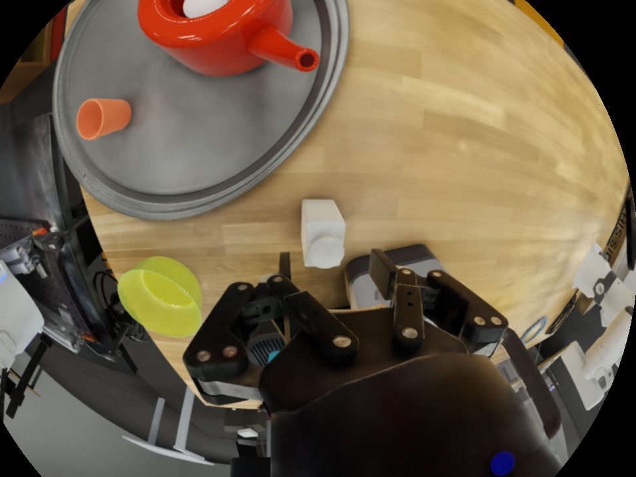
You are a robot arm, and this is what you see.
Find the left/right offset of the yellow bowl at [169, 303] relative to the tips of the gripper. [centimetres]
left: 21.1 cm

Find the left/right offset of the orange cup at [114, 112] relative to the tips of the gripper. [centimetres]
left: 18.7 cm

Find the left/right offset of the white small bottle at [313, 222] relative to the tips of the gripper. [centimetres]
left: 1.0 cm

Find the left/right offset of the spot at pixel [366, 22] relative to the tips of the gripper. [centimetres]
right: 4.1 cm

Find the left/right offset of the spot at pixel [346, 232] relative to the tips of the gripper. [centimetres]
right: 3.4 cm

